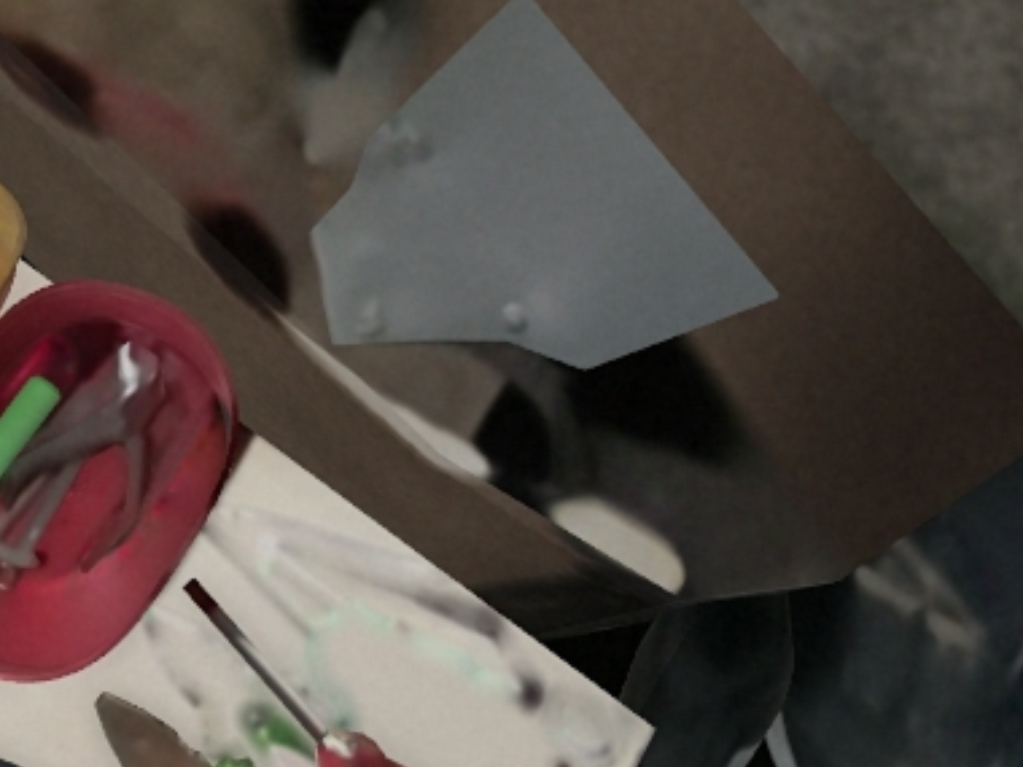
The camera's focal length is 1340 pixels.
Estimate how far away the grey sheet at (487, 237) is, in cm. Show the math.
Actual span ~ 16.6 cm
Edge pixels: (388, 118), (595, 365)
Apparent span = sqrt((595 - 388)**2 + (365 - 118)**2) = 322 px
Depth = focal length * actual span / apparent span = 1340 * 16.6 / 322 = 69.1 cm
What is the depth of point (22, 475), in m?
0.616
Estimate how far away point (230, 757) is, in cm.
60.4
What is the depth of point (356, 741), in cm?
58.4
